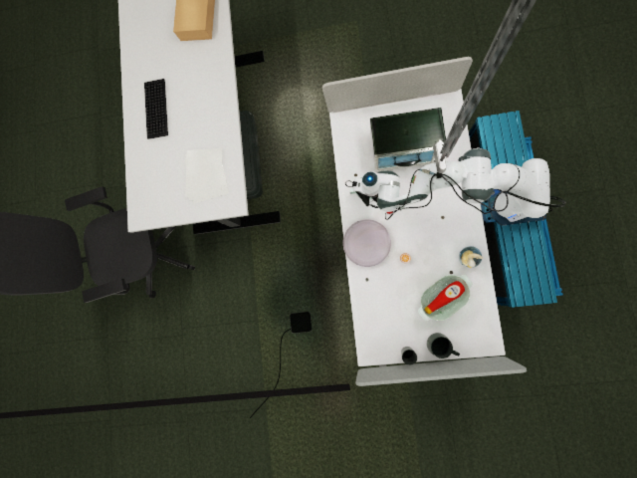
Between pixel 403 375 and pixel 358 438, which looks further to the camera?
pixel 358 438

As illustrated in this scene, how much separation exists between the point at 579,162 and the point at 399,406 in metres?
2.049

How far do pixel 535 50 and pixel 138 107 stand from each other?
2727 millimetres

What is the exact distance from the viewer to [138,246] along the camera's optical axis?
247.1cm

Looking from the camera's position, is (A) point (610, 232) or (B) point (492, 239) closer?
(B) point (492, 239)

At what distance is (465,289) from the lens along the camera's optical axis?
6.602ft

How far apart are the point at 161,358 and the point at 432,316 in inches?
79.20

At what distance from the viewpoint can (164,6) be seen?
237.6 cm

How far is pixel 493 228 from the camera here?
214.2cm

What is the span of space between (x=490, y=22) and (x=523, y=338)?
225.8 centimetres

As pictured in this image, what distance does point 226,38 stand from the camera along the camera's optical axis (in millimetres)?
2285

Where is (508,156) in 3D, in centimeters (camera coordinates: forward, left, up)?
(210.7, -104.2, 45.1)

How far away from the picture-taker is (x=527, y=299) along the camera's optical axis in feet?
6.568

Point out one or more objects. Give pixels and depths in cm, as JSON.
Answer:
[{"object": "plate", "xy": [369, 236], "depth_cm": 215.8}, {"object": "black mug", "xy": [442, 348], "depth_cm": 202.9}, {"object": "black keyboard", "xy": [157, 121], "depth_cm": 226.0}, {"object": "white paper", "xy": [200, 184], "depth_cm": 218.6}]

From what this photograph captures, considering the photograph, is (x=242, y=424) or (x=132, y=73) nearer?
(x=132, y=73)

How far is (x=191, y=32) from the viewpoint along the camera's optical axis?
224.0cm

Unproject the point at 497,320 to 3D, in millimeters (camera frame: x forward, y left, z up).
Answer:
(2010, -937, -426)

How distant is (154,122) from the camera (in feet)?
7.434
